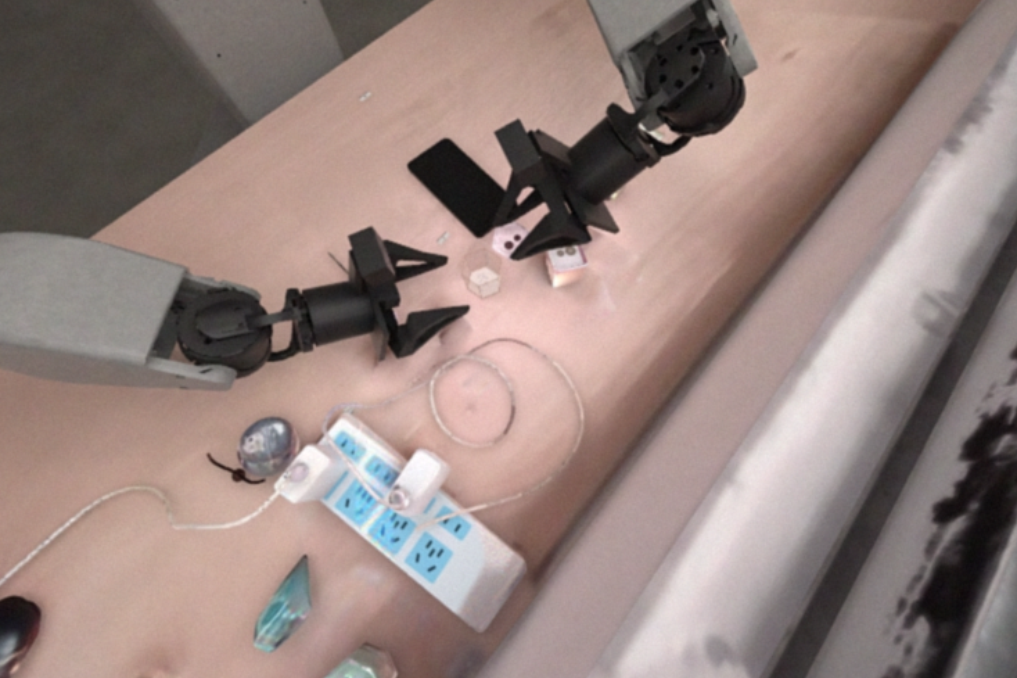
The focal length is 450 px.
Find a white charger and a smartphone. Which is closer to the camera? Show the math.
White charger: pixel (416, 492), depth ~ 37.9 cm
Smartphone: pixel (462, 194), depth ~ 57.9 cm
Depths: 37.9 < 57.9
Closer: white charger
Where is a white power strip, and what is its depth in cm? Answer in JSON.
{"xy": [469, 559], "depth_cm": 41.2}
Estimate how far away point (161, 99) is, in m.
1.603
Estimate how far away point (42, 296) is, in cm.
32.0
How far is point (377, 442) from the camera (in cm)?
44.9
